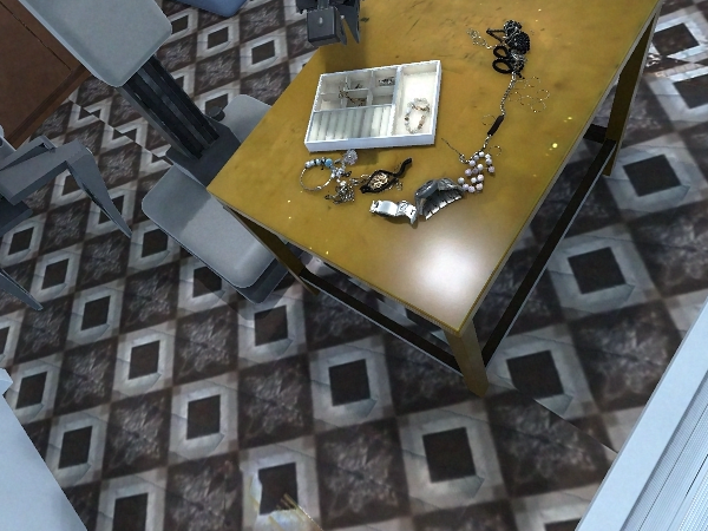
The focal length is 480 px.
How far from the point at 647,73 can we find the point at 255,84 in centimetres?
123.1

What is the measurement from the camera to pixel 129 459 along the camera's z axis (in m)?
1.243

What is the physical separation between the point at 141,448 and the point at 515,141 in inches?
45.58

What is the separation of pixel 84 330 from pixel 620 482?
4.731 ft

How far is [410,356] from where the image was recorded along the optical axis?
1141 mm

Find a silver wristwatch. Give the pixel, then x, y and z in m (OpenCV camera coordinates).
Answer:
(424, 198), at (0.099, -0.095, 0.682)

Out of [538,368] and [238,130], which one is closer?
[538,368]

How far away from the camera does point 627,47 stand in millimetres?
721

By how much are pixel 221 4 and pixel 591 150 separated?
1503 mm

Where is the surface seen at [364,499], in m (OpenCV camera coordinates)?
(0.021, 0.497, 1.044)

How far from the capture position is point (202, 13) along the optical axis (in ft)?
6.630

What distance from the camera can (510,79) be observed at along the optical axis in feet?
2.494

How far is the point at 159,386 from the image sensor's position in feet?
4.288

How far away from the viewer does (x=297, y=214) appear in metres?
0.773

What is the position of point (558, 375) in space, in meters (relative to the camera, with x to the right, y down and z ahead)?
(0.431, 0.231, 1.032)

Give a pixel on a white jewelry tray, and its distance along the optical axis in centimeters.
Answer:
(359, 130), 78.1 centimeters

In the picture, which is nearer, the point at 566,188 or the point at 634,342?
the point at 634,342

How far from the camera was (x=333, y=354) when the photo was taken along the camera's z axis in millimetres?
1199

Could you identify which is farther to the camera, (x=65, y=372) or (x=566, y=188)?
(x=65, y=372)
